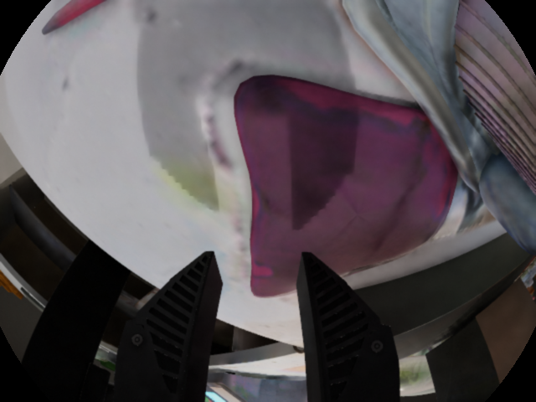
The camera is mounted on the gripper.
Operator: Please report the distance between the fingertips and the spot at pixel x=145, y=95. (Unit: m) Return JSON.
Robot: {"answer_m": 0.103}
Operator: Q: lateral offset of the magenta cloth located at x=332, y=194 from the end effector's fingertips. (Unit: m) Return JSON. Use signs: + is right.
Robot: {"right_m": 0.037}
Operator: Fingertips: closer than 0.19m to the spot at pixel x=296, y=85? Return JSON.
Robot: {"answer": true}
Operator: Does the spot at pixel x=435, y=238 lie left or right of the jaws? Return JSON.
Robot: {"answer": "right"}
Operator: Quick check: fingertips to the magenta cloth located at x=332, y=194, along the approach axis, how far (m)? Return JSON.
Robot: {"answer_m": 0.022}
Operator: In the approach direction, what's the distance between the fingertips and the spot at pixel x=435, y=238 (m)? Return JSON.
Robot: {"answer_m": 0.031}
